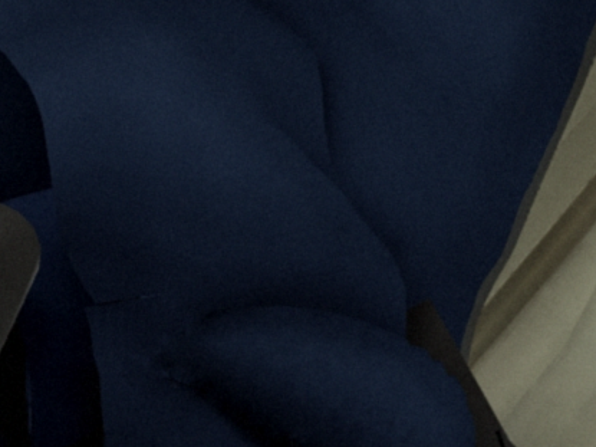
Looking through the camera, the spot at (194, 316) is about 112 millimeters away.
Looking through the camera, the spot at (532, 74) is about 146 millimeters away.
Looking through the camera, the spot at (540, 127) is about 152 millimeters away.
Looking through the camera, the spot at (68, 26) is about 119 millimeters away.
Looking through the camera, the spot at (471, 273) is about 146 millimeters away.
